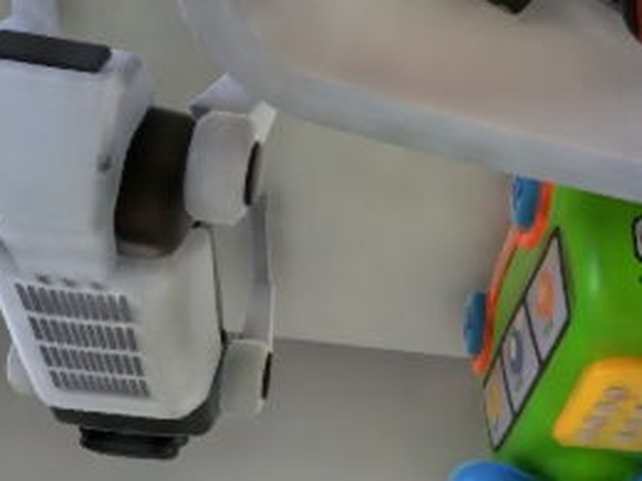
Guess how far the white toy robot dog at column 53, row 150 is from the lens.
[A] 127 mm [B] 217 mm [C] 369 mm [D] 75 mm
A
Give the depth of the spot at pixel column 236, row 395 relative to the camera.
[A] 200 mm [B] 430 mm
A
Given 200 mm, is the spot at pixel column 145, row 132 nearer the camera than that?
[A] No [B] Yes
B
